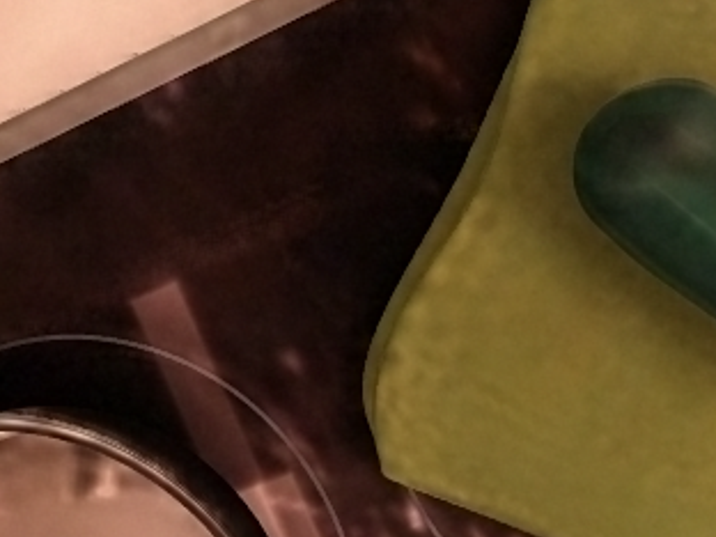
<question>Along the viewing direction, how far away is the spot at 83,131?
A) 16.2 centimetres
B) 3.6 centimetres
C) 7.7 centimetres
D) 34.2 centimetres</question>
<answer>A)</answer>
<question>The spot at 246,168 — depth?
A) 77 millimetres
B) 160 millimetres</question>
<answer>B)</answer>
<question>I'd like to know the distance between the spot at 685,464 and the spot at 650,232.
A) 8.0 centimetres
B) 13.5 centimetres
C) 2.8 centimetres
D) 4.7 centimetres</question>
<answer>D)</answer>
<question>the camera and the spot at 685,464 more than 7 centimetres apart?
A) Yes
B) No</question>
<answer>A)</answer>
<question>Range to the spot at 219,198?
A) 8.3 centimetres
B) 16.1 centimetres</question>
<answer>B)</answer>
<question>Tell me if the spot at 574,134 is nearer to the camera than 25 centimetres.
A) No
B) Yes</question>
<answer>B)</answer>
